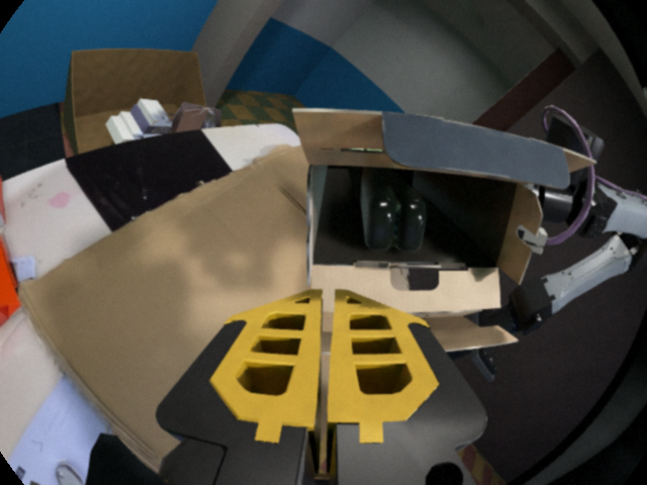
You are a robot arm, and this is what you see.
<question>Who's farther from the camera here, the spot at pixel <192, 228> or the small white leaflet seen at <26, 270>?</question>
<answer>The spot at pixel <192, 228> is more distant.</answer>
<question>From the camera, how far is the spot at pixel <202, 243>?</question>
<answer>The depth is 40 centimetres.</answer>
<question>how far away is the spot at pixel <280, 204> from the camera in this shot</question>
<answer>About 58 centimetres.</answer>
<question>Compared with the spot at pixel <157, 303>, is the spot at pixel <416, 355> farther from the camera?</question>
<answer>No</answer>
<question>Estimate how far from the lens the spot at pixel <232, 256> is.</question>
<answer>Maybe 42 centimetres.</answer>
<question>Distance of the spot at pixel <265, 165> from the lens?</question>
<answer>It's about 63 centimetres away.</answer>
